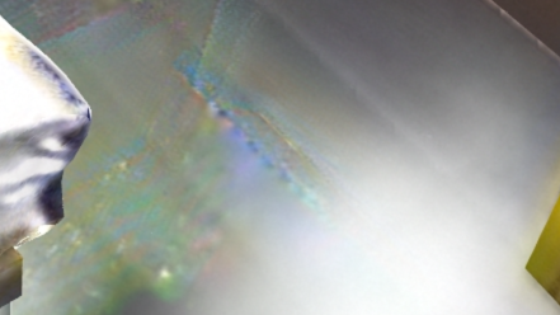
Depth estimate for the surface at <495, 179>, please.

1.51 m.

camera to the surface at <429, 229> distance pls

1.43 m.

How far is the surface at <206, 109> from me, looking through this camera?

1.49 m.

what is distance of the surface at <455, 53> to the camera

1.65 m.

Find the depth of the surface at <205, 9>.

1.61 m.

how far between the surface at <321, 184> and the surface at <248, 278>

0.18 m.

